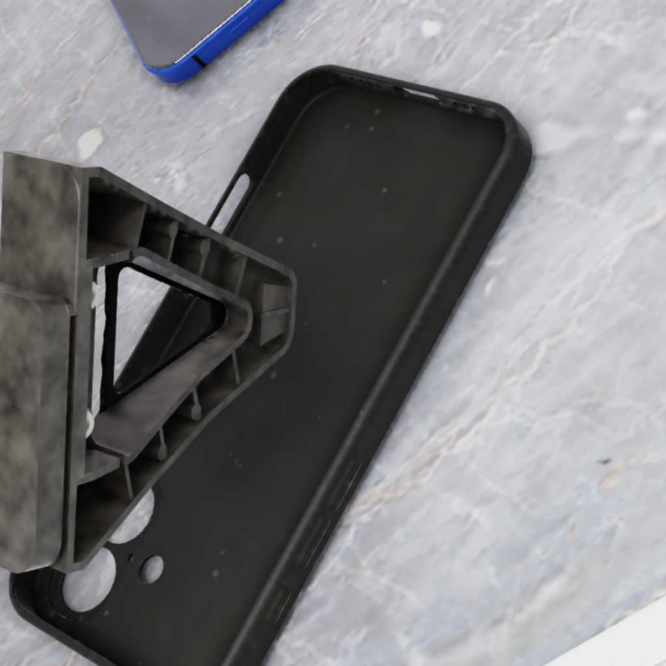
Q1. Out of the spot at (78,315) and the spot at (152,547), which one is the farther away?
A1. spot at (152,547)

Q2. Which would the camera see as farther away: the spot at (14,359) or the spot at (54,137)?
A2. spot at (54,137)

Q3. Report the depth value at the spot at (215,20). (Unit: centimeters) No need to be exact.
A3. 48

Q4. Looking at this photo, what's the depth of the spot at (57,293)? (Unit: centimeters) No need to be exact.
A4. 30

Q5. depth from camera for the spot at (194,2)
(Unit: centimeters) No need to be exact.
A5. 49

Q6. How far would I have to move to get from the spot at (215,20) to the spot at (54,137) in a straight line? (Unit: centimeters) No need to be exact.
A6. 6

